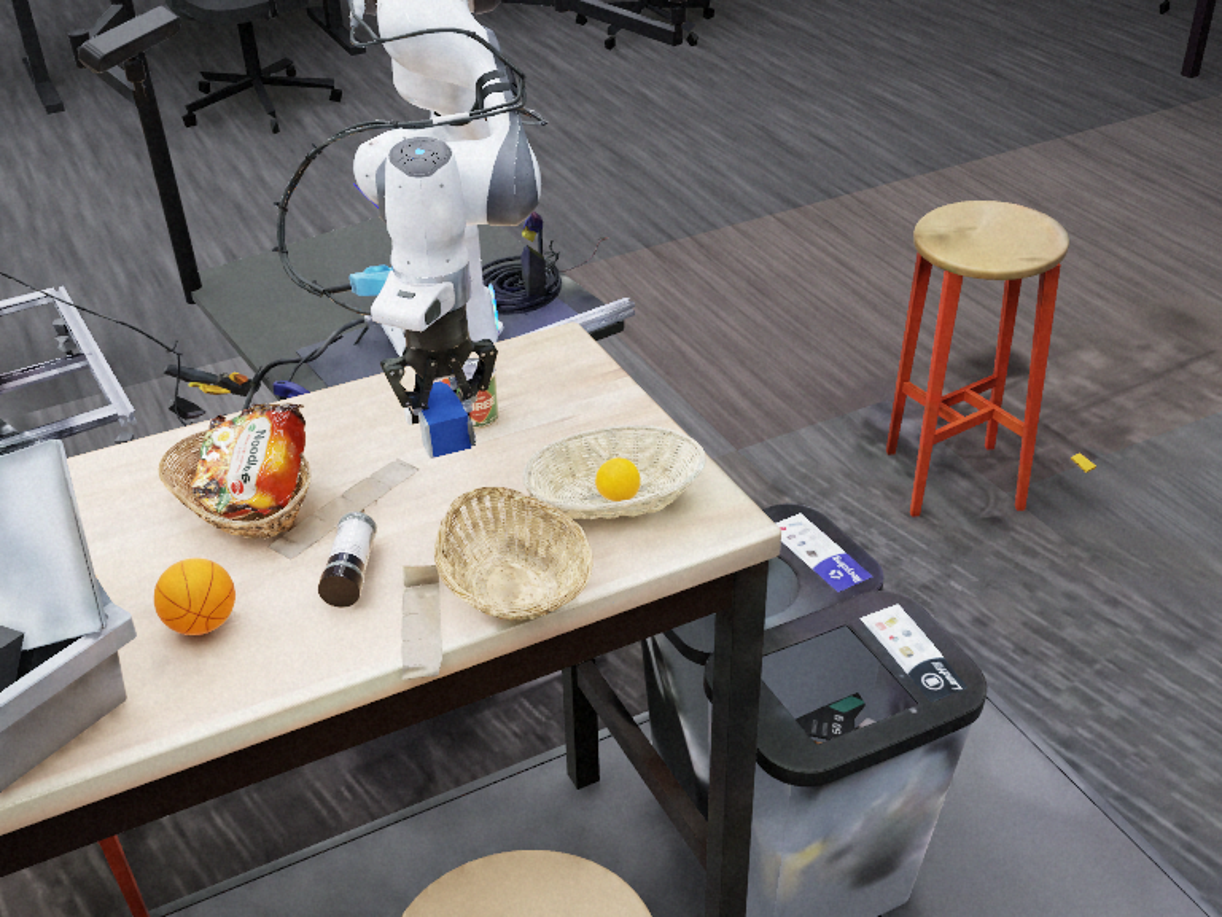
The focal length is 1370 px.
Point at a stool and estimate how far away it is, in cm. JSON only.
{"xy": [977, 244], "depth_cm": 298.9}
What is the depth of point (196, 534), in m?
1.720
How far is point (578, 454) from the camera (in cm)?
178.4
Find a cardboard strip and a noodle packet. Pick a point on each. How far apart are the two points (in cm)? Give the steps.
Cardboard strip: pixel (325, 526), depth ~ 172.5 cm
Noodle packet: pixel (268, 476), depth ~ 169.8 cm
Gap in the image plane ~ 9.1 cm
Depth gap = 172.5 - 169.8 = 2.7 cm
Total distance = sqrt(gap in the image plane**2 + depth gap**2) = sqrt(9.1**2 + 2.7**2) = 9.5 cm
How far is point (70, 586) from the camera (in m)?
1.395
